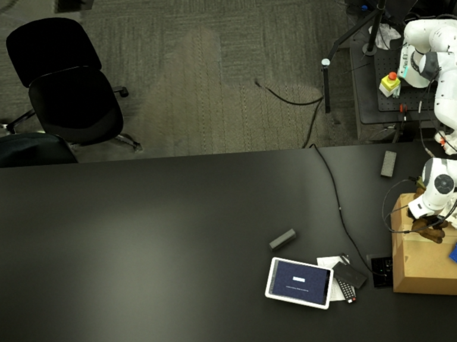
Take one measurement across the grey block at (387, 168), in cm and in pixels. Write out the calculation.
True size: about 12.9 cm
Opposite edges: (385, 178), (391, 152)
Size in the image = sqrt((391 - 385)^2 + (178 - 152)^2) = 27 px
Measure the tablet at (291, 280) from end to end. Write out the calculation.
True size: about 27.0 cm
Opposite edges: (268, 276), (330, 289)
Size in the image = sqrt((330 - 268)^2 + (289 - 276)^2) = 63 px
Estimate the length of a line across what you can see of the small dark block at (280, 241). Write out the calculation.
True size: about 13.3 cm
Opposite edges: (270, 248), (295, 232)
Size in the image = sqrt((295 - 270)^2 + (248 - 232)^2) = 30 px
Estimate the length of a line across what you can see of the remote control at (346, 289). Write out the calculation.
True size: about 9.6 cm
Opposite edges: (342, 281), (352, 302)
Size in the image = sqrt((352 - 342)^2 + (302 - 281)^2) = 23 px
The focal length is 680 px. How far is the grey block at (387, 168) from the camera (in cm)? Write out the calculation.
Depth = focal length * true size / size in the image = 680 * 12.9 / 27 = 324.9 cm
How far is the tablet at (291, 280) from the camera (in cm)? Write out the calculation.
Depth = focal length * true size / size in the image = 680 * 27.0 / 63 = 291.4 cm
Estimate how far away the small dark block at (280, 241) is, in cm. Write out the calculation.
Depth = focal length * true size / size in the image = 680 * 13.3 / 30 = 301.5 cm
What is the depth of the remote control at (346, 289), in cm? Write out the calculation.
Depth = focal length * true size / size in the image = 680 * 9.6 / 23 = 283.8 cm
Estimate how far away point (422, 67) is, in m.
2.498
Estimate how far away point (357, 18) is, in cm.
330.0
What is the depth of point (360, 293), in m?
2.928
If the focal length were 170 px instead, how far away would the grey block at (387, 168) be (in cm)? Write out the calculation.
Depth = focal length * true size / size in the image = 170 * 12.9 / 27 = 81.2 cm
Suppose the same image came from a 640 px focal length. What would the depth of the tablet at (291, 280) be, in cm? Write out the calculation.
Depth = focal length * true size / size in the image = 640 * 27.0 / 63 = 274.3 cm
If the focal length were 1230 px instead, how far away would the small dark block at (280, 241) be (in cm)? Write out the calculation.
Depth = focal length * true size / size in the image = 1230 * 13.3 / 30 = 545.3 cm
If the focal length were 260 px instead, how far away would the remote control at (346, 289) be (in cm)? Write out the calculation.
Depth = focal length * true size / size in the image = 260 * 9.6 / 23 = 108.5 cm
